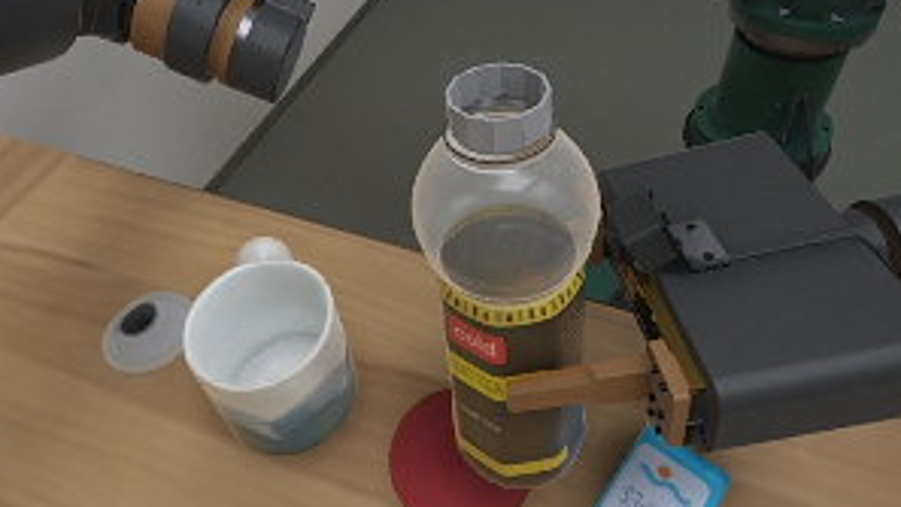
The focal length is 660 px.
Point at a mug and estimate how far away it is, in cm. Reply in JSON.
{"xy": [283, 384], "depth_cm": 36.0}
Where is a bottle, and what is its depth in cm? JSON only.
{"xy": [508, 277], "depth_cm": 22.8}
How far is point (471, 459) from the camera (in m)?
0.338
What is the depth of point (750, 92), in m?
0.622
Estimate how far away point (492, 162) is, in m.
0.216
